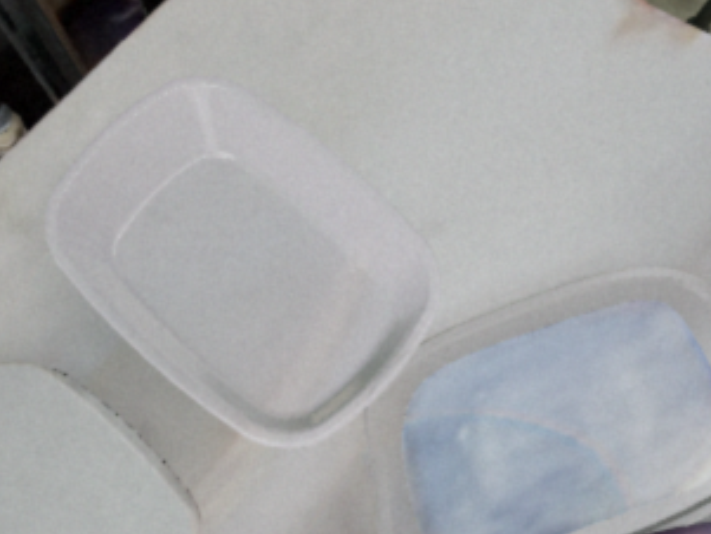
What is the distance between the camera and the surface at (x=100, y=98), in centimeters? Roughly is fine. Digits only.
43
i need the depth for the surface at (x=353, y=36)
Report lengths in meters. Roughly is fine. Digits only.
0.46
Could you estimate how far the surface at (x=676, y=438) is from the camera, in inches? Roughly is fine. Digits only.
15
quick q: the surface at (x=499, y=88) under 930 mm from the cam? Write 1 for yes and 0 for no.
1
